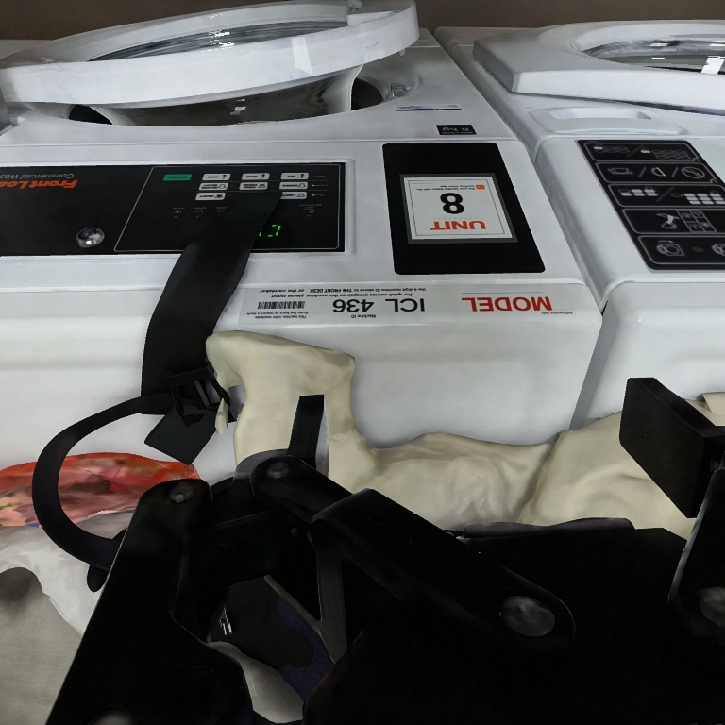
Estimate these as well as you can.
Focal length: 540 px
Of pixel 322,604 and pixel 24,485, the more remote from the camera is pixel 24,485.
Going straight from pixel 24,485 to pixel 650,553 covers 45 cm.
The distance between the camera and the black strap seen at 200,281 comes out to 37 cm.
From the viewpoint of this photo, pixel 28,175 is 48 cm away.
